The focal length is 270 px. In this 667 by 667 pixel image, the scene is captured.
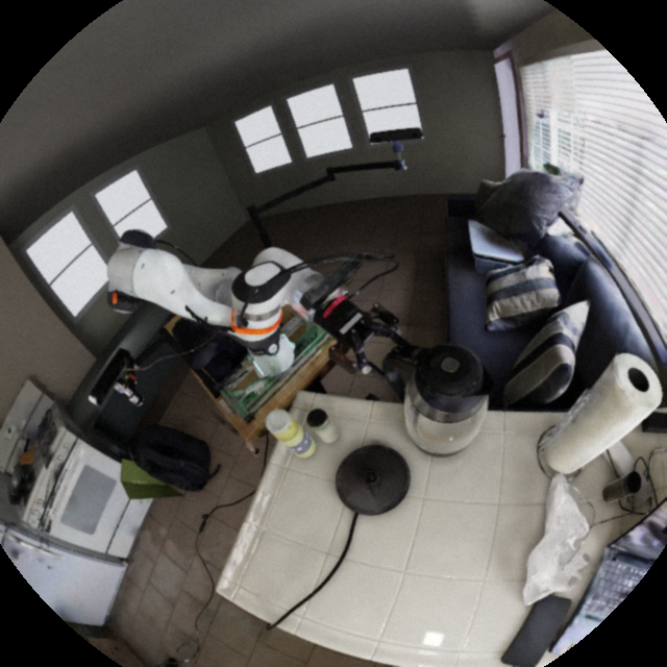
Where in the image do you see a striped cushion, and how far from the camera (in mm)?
(534, 290), 1056 mm

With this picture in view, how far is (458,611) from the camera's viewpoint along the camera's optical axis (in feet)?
0.846

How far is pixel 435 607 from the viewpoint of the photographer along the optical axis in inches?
10.96

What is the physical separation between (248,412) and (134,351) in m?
1.192

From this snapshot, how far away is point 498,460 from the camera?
437 mm

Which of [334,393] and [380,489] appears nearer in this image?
[380,489]

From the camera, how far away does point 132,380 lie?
66.9 centimetres

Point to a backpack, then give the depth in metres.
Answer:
[159,460], 1.302 metres

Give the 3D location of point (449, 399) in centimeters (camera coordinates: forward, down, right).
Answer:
(35.3, 9.4, 16.4)

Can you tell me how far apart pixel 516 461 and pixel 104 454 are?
79.99 inches

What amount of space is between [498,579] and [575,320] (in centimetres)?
87.2

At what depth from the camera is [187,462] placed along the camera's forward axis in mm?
1450

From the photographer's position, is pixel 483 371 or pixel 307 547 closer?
pixel 483 371

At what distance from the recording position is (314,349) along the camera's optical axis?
1.024m

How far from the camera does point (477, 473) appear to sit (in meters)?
0.436

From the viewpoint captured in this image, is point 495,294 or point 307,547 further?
point 495,294

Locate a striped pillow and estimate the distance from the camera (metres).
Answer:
(554, 342), 0.692 metres

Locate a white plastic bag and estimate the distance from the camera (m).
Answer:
[568,519], 0.265 m

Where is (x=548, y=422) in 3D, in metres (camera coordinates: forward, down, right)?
(0.440, 0.194, 0.469)

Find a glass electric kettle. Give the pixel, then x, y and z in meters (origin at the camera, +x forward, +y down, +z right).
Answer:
[445, 427], at (0.381, 0.147, 0.174)

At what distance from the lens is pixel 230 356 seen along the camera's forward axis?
1.039m

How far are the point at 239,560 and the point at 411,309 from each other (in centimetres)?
200.6
